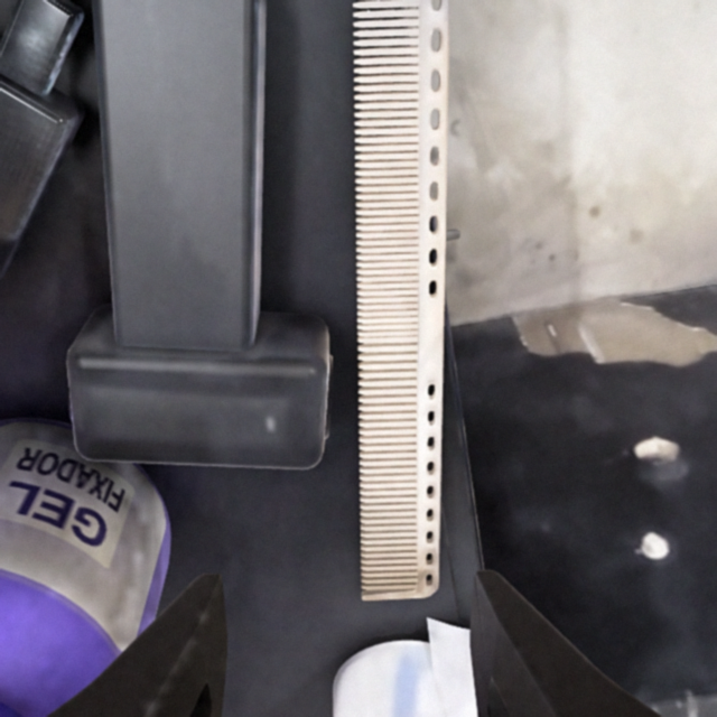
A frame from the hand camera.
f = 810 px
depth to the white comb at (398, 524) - 287 millimetres
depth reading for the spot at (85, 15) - 209 millimetres
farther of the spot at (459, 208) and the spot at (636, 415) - The spot at (459, 208)
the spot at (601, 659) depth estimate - 628 millimetres
